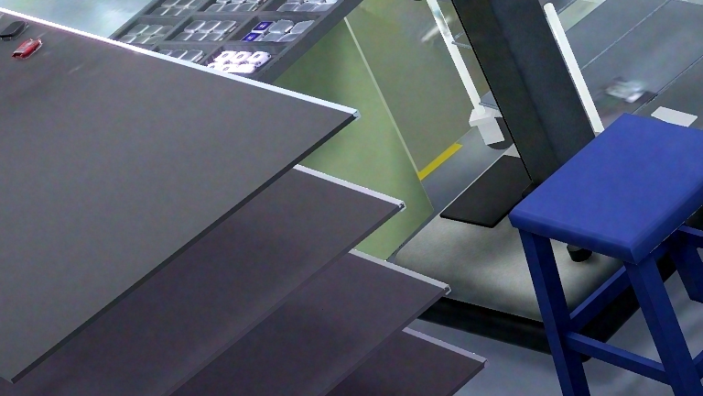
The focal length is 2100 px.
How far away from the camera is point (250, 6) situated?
4.106 meters

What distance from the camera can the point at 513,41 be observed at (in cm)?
362.8

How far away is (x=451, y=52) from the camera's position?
446.0 centimetres

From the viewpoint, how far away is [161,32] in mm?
4264

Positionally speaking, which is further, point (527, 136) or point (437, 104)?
point (437, 104)

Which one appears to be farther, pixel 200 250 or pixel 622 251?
pixel 622 251

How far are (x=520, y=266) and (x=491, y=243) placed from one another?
0.394ft

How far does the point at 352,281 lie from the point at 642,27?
159.8 centimetres

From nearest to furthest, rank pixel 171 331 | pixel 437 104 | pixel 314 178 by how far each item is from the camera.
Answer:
1. pixel 171 331
2. pixel 314 178
3. pixel 437 104

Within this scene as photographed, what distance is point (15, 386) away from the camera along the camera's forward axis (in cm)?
292.1

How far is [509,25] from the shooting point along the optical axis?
3615 millimetres

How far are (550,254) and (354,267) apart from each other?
0.514m

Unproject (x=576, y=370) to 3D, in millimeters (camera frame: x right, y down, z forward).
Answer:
(391, 300, 3655)

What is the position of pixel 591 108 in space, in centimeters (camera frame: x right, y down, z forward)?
(47.4, -17.6, 414.7)

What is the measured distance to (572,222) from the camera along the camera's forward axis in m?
3.386

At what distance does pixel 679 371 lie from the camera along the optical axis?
336.3 centimetres

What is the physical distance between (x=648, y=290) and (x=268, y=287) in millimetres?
726
